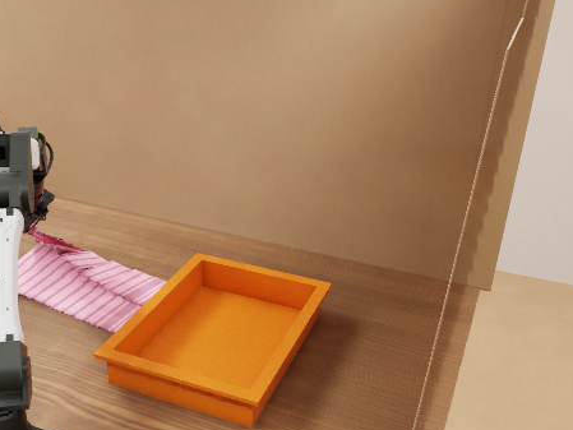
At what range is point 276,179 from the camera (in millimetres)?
1538

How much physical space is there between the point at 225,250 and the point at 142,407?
0.541 m

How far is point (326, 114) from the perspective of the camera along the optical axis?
144.5cm

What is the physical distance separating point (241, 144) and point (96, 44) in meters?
0.404

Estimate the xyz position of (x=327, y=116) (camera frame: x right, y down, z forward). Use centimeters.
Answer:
(8.2, -19.9, 144.6)

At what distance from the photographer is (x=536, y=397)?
235.0cm

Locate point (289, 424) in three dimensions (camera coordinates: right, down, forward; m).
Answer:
(0.004, 0.324, 1.069)

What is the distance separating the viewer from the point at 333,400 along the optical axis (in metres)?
1.127

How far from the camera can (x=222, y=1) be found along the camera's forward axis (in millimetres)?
1435

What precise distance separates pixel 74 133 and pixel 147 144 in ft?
0.666

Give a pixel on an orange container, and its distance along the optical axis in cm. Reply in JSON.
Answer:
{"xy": [178, 342], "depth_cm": 123.6}

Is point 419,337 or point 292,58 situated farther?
point 292,58

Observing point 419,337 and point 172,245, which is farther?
point 172,245

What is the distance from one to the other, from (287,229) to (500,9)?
61.7 centimetres

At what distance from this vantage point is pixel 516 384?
240.5 centimetres

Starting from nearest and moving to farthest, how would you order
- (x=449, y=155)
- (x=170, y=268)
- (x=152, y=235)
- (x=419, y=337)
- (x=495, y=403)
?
1. (x=419, y=337)
2. (x=449, y=155)
3. (x=170, y=268)
4. (x=152, y=235)
5. (x=495, y=403)

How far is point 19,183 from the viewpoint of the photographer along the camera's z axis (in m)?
0.999

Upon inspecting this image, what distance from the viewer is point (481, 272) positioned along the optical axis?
1.453 metres
